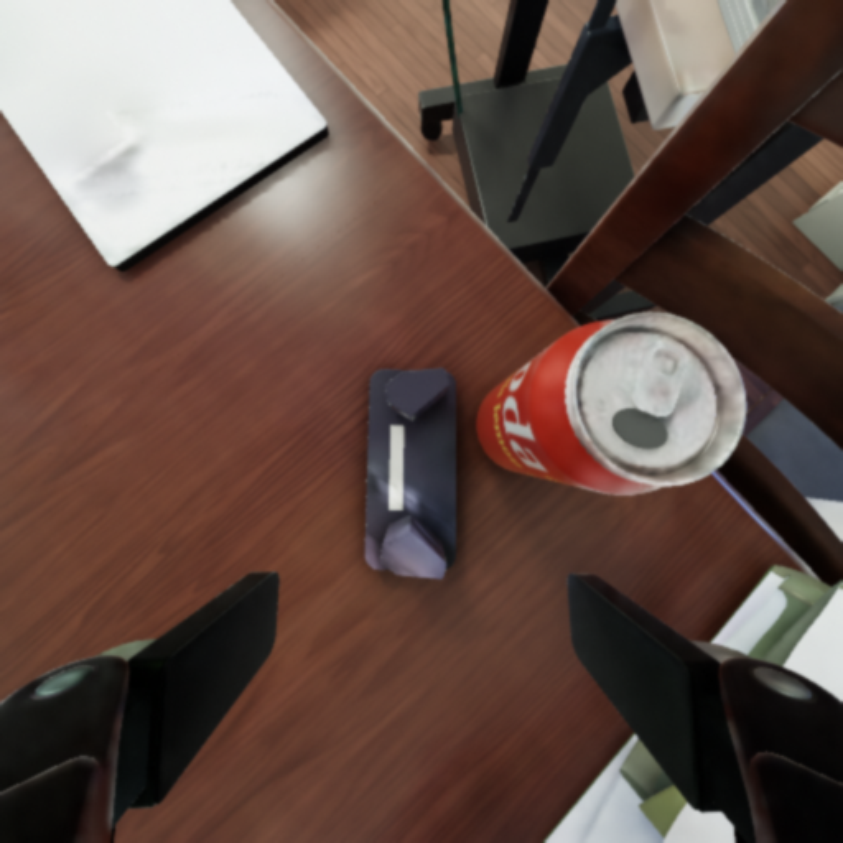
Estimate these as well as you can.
- The red soda can @ (554, 420) width?
- 6.0 cm
